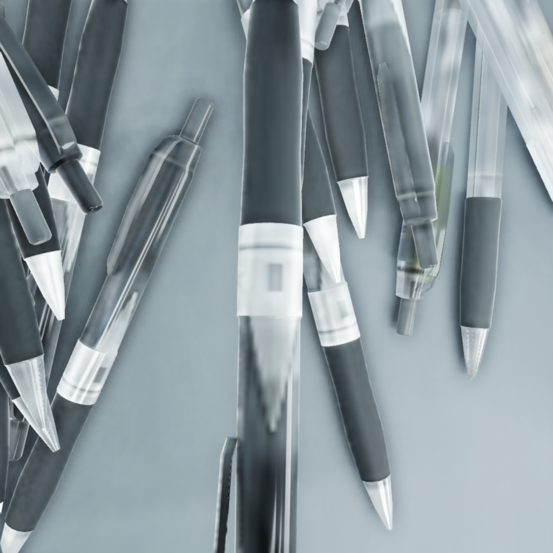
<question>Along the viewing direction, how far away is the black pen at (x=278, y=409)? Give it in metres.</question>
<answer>Around 0.092 m</answer>
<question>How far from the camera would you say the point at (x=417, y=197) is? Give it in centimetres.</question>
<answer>Around 14.3 cm</answer>
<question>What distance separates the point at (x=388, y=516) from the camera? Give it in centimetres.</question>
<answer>Around 16.0 cm</answer>
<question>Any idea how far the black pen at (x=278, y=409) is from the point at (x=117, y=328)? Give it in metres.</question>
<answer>Around 0.075 m</answer>
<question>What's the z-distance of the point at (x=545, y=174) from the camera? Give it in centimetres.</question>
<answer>Around 15.2 cm</answer>
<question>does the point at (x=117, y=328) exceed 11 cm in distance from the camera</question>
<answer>Yes</answer>
